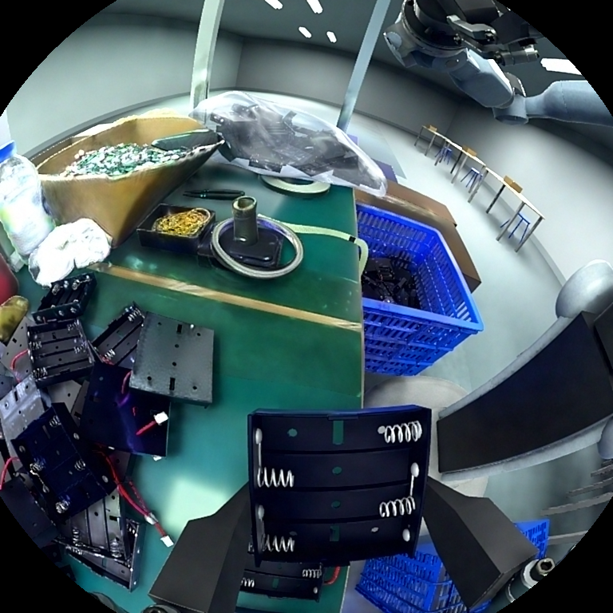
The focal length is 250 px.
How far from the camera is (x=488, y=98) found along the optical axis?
8.93 inches

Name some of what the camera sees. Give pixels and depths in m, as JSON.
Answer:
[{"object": "blue crate", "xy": [476, 322], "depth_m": 0.502}, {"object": "black battery holder", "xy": [372, 468], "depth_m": 0.075}, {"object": "large clear plastic bag", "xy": [282, 148], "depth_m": 0.369}]

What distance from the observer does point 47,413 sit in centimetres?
8.1

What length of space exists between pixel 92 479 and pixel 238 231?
249mm

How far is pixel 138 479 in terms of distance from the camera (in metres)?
0.118

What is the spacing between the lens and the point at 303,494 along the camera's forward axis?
0.239 feet

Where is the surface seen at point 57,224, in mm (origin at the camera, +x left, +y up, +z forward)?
(380, 125, 227)

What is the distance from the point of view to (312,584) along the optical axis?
95 mm

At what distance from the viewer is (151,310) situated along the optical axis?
20.4cm

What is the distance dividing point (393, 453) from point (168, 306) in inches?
8.58

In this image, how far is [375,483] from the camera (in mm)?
73

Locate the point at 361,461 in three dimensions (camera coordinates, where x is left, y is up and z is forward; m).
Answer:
(-0.020, -0.056, 0.076)

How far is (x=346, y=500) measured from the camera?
0.072 meters

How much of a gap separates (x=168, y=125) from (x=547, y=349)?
79.0cm

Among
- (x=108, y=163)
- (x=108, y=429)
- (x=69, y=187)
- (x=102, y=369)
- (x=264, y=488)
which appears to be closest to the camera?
(x=264, y=488)

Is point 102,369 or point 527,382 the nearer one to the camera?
point 102,369

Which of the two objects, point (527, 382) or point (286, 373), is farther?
point (527, 382)

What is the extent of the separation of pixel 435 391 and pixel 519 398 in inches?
17.34
